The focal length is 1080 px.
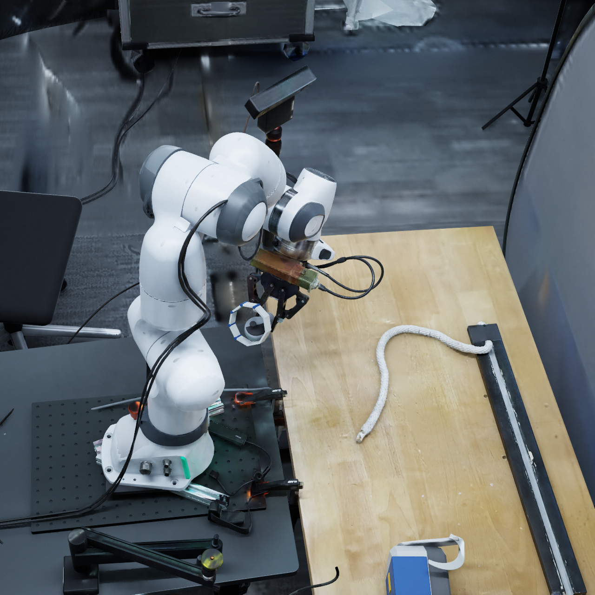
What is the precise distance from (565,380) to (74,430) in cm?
127.4

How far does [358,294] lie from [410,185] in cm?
143.6

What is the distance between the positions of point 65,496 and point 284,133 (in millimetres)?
2211

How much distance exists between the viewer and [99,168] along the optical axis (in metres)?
3.867

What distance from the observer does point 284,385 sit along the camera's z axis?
2.370 m

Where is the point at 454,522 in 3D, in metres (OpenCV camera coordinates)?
(0.314, 0.451, 2.172)

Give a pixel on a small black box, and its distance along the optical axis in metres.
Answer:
(212, 428), 2.245 metres

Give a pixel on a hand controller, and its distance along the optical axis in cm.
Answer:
[261,329], 223.1 cm

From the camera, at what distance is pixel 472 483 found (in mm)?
2236

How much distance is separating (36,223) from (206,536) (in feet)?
4.032

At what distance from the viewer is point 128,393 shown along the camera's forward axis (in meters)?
2.318

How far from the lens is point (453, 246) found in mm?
2686

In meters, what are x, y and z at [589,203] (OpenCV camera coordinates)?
(0.702, -0.226, 2.602)

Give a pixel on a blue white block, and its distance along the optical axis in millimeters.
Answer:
[425,577], 1982 millimeters

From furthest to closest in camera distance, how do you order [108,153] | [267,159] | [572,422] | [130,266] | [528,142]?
[108,153] > [130,266] > [528,142] > [572,422] > [267,159]

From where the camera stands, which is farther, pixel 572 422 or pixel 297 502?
pixel 572 422

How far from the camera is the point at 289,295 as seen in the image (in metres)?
2.246

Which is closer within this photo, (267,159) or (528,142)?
(267,159)

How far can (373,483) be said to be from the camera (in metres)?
2.220

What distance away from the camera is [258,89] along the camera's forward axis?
91.50 inches

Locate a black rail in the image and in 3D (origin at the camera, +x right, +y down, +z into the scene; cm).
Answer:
(555, 548), at (51.1, 49.7, 214.3)

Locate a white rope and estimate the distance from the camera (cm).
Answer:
[397, 330], 247.5 cm
